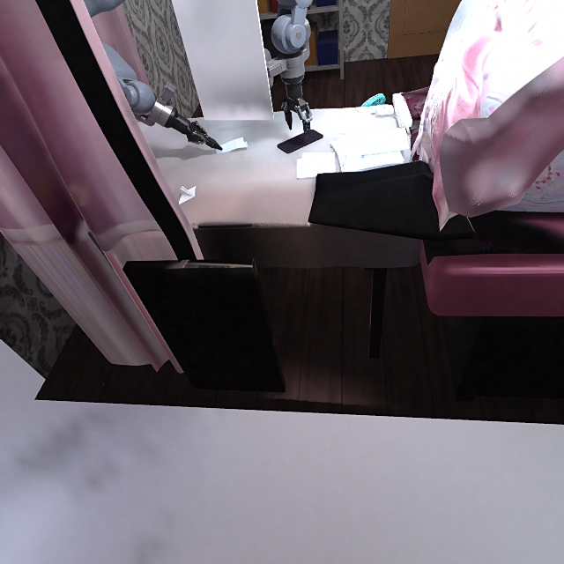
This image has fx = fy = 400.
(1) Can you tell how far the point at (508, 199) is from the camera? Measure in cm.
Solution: 81.0 centimeters
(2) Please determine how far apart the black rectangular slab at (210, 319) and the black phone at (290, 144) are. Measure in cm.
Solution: 63.7 centimeters
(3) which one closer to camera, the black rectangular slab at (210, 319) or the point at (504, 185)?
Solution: the point at (504, 185)
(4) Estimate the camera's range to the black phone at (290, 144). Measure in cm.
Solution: 134.3 centimeters
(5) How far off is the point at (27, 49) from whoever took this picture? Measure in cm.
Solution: 79.7 centimeters
